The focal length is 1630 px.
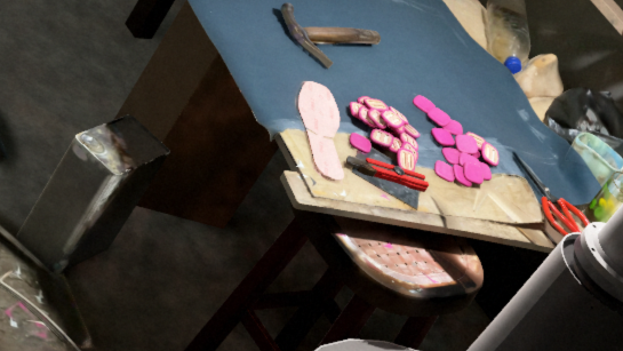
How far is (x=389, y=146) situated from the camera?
8.746 ft

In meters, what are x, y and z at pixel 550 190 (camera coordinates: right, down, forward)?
(0.416, 0.026, 2.841)

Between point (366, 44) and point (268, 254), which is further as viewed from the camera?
point (366, 44)

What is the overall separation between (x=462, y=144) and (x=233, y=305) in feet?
1.569

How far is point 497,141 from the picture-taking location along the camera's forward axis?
288.0 centimetres

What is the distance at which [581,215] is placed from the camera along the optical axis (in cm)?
281.3

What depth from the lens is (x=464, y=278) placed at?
2624 mm

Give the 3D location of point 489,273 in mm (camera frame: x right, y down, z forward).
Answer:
(379, 209, 3464)

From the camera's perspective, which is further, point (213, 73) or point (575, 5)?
point (575, 5)

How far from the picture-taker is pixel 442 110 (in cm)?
288.9

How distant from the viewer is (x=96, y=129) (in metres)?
2.779

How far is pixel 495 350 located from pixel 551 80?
41.79 inches

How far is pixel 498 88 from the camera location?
305.8 centimetres

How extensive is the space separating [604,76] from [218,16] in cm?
89.3

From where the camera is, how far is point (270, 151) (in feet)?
10.115

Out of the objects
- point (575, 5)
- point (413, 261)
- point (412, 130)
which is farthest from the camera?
point (575, 5)

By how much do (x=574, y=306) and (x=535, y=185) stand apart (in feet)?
2.317

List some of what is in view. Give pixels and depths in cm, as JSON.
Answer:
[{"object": "stool", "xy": [452, 277], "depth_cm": 261.3}, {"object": "clear bottle", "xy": [503, 34], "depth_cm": 316.4}, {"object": "dark mat", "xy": [392, 189], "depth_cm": 260.6}, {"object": "pale pink insole", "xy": [313, 97], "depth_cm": 268.9}, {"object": "dark grey rectangular container", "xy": [69, 226], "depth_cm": 277.7}]
